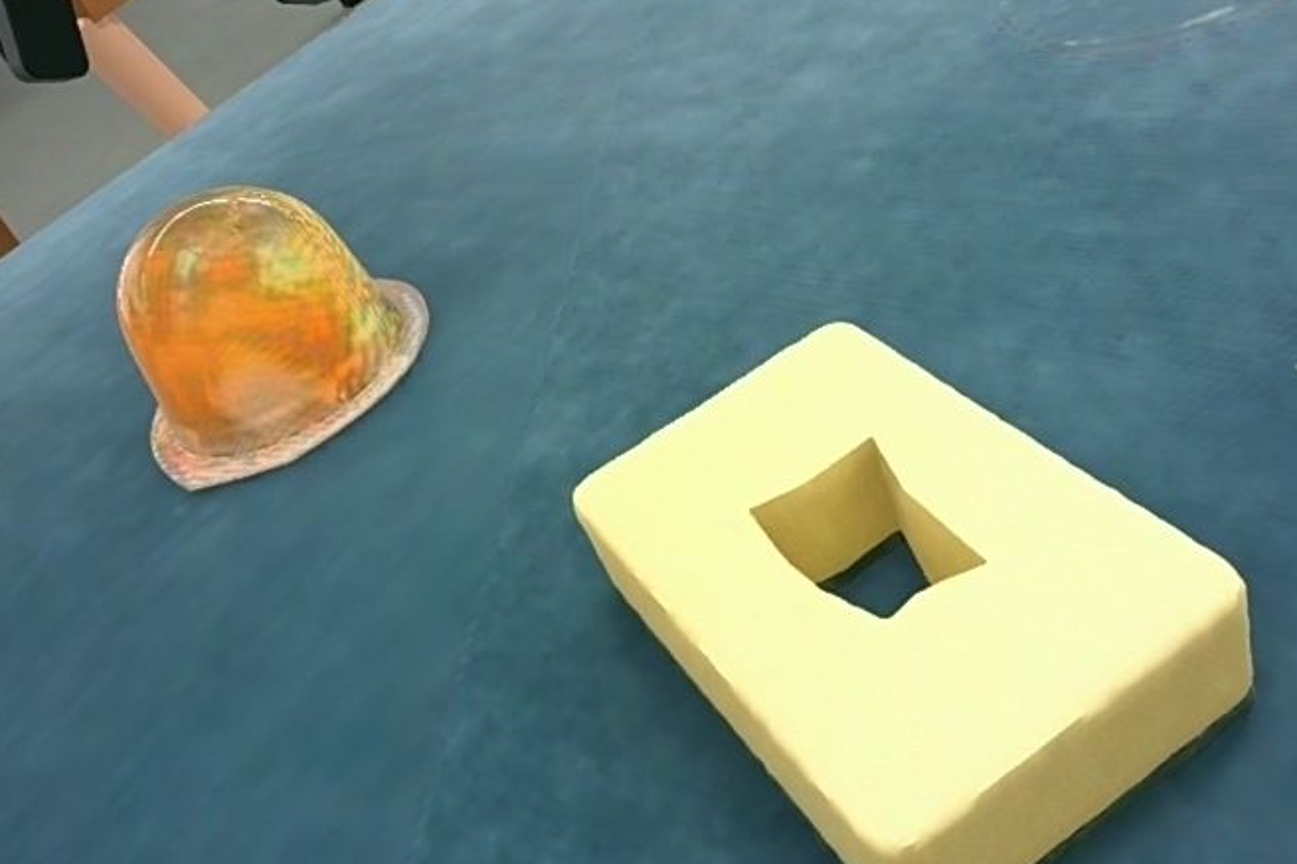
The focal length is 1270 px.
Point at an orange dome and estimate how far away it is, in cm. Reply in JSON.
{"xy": [212, 321], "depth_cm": 33.8}
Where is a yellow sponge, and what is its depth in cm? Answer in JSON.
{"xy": [910, 758], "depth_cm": 18.3}
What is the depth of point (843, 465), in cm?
23.6
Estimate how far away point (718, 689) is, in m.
0.216
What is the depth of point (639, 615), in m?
0.259
